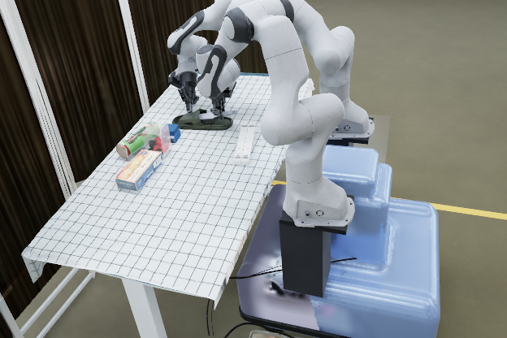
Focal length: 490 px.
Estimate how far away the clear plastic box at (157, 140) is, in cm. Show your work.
Physical span ≈ 11.0 cm
Edges: (143, 143), (170, 138)
Span in the image = √((170 − 143)² + (143 − 138)²) = 27 px
Distance = focal length × physical span ÷ span in the image = 490 × 11.0 ÷ 27 = 199.6 cm
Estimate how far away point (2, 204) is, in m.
1.855
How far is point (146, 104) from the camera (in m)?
2.676
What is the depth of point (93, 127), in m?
2.637
